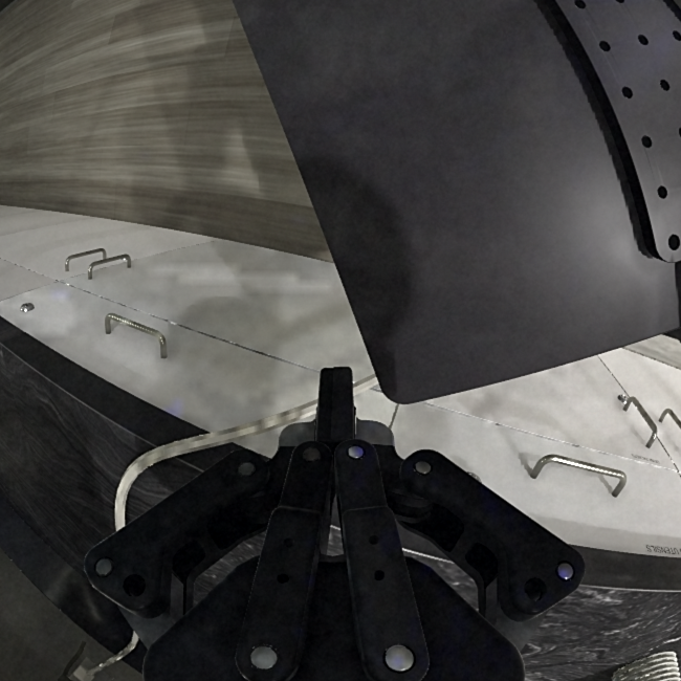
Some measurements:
Operator: please estimate depth for the white power cord @ [175, 449]
(Unit: inches)
Robot: 9.3
Operator: please estimate depth for pixel [528, 200]
(Unit: inches)
Robot: 6.2
Operator: please estimate depth for pixel [174, 408]
(Unit: inches)
Robot: 12.4
Operator: please estimate depth for pixel [312, 352]
(Unit: inches)
Robot: 18.3
Operator: please estimate depth for pixel [437, 285]
(Unit: inches)
Robot: 7.4
Operator: please estimate depth for pixel [593, 290]
(Unit: inches)
Robot: 6.3
